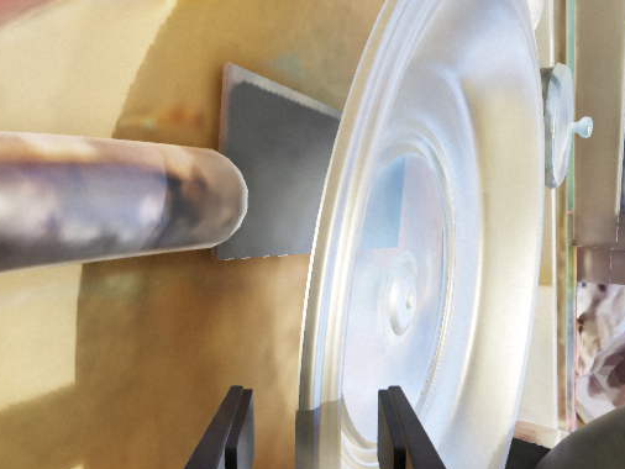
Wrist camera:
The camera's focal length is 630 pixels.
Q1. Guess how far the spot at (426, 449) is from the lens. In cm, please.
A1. Estimated at 14.6 centimetres.

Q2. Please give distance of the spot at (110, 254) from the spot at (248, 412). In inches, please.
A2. Approximately 2.3 inches.

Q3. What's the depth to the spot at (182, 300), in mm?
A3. It's 223 millimetres away.

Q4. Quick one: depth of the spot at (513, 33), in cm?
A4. That's 34.2 centimetres.

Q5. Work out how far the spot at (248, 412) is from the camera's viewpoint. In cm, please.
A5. 17.6 centimetres, roughly.

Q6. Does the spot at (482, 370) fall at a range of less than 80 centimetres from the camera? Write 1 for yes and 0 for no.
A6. 1

